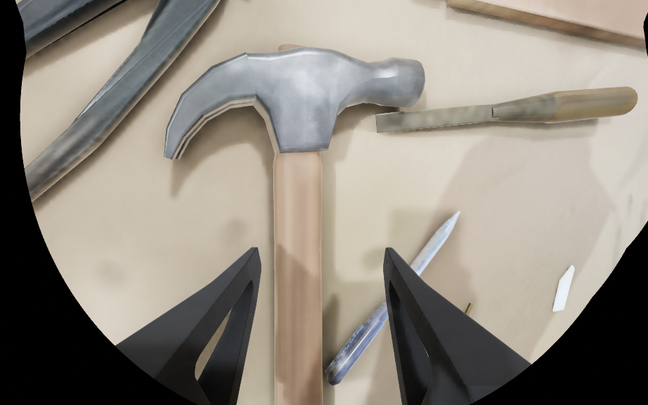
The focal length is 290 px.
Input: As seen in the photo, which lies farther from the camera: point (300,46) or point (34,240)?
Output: Point (300,46).
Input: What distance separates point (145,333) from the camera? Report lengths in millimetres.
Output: 76 mm.
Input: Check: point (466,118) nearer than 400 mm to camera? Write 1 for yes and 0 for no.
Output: 1
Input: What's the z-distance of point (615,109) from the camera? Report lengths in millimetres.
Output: 214 mm.
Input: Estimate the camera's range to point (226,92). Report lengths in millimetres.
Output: 129 mm.
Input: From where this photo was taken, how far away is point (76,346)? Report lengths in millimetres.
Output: 14 mm.
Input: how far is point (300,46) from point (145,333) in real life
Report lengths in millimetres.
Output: 133 mm.
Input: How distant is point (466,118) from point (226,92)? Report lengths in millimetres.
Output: 153 mm.
